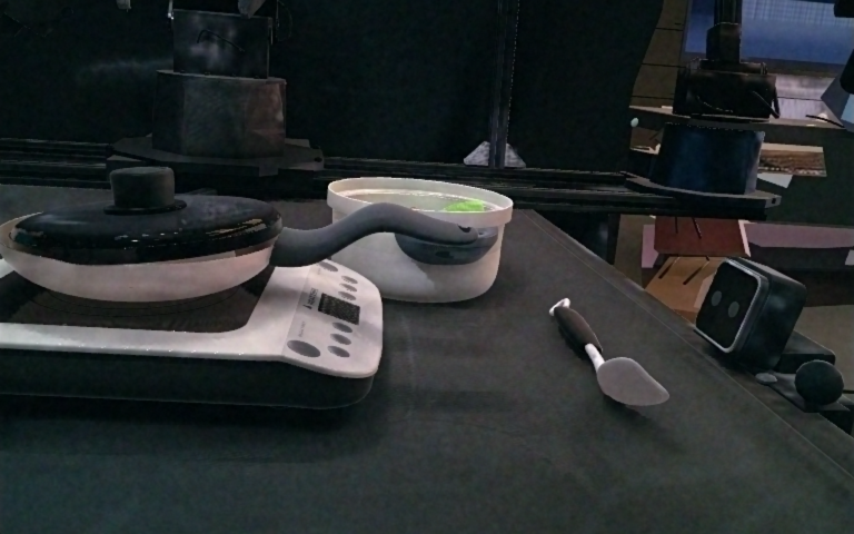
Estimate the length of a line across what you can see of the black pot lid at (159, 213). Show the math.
Physical size ≈ 10.3 cm
Edges: (17, 222), (273, 206)
Size in the image = sqrt((273 - 17)^2 + (222 - 206)^2) = 256 px
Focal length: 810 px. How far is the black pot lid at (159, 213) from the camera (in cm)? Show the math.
Distance from the camera = focal length * physical size / size in the image = 810 * 10.3 / 256 = 32.6 cm
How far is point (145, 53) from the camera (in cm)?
95.9
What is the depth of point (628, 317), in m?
0.481
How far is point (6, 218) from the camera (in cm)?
61.3
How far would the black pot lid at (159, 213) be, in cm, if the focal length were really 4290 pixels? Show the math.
Distance from the camera = focal length * physical size / size in the image = 4290 * 10.3 / 256 = 172.6 cm
